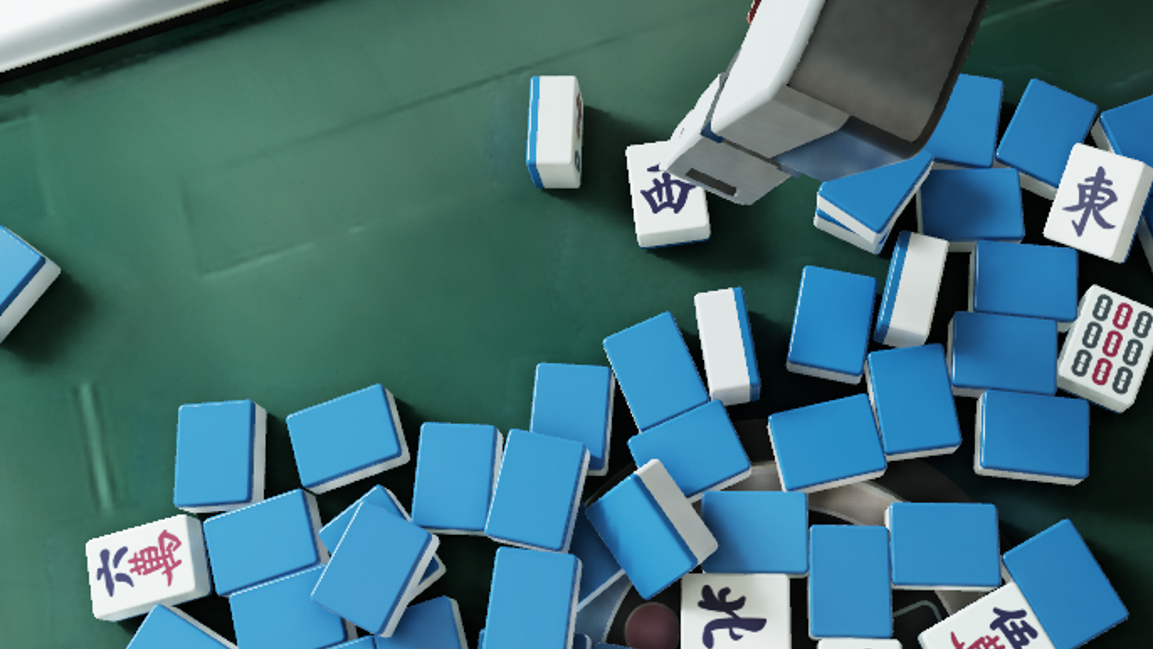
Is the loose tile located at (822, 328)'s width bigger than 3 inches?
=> no
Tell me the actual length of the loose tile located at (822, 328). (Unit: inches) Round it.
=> 2 inches
